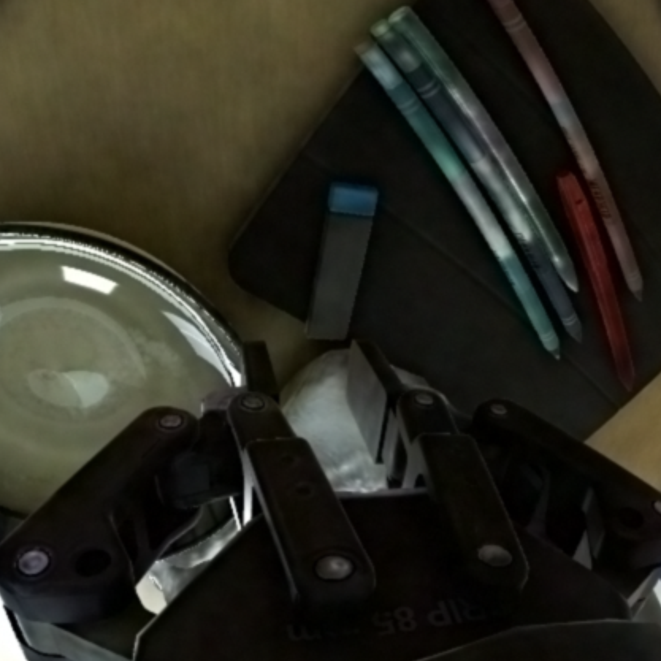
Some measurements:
1. Which sits further from the lens, the blue-grey white pencil at 443,113 or the red pen at 584,225? Return JSON.
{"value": "red pen"}
2. Estimate depth: the teal pen at 455,175. In cm, please. Return JSON.
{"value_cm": 21.6}
3. How far into the scene is the pink pencil at 573,127, counting from the camera in cm? Return JSON.
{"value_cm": 21.1}
4. distance from camera to the pale green pen at 508,160 in cm? Return JSON.
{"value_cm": 21.5}
5. Roughly how far is the teal pen at 455,175 from the pale green pen at 508,160 in the actual scene in cm? Return JSON.
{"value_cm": 2.3}
